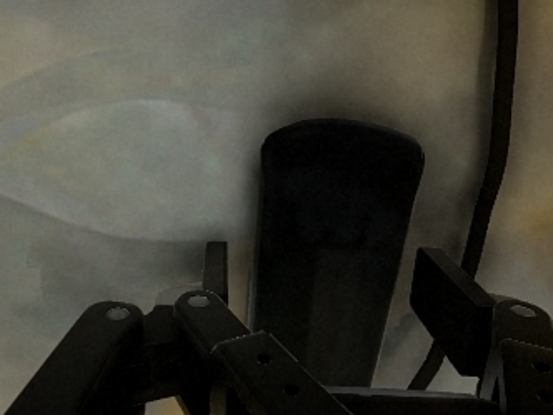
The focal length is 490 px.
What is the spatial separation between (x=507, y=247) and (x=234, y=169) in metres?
0.103

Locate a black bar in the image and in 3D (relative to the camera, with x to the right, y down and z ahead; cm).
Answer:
(318, 229), at (1.2, 0.6, 15.5)

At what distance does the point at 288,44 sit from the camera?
0.447 ft

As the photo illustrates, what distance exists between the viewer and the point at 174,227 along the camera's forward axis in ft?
0.478

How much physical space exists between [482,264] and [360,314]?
0.050m

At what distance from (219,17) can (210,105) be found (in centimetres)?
2.4

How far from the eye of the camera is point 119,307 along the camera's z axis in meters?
0.109

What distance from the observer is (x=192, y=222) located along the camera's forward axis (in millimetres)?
148

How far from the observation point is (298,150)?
14.7cm

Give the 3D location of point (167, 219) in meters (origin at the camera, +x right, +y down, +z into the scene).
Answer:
(-0.033, 0.003, 0.144)

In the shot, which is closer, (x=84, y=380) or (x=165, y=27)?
(x=84, y=380)

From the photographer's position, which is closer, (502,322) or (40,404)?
(40,404)

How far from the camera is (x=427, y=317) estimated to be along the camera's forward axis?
15.8 centimetres

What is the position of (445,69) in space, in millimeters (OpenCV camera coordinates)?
(52, -44, 162)

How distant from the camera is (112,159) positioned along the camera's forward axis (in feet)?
0.432

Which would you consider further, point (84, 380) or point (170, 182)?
point (170, 182)

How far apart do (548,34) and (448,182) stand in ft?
0.177

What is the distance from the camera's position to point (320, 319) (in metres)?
0.171
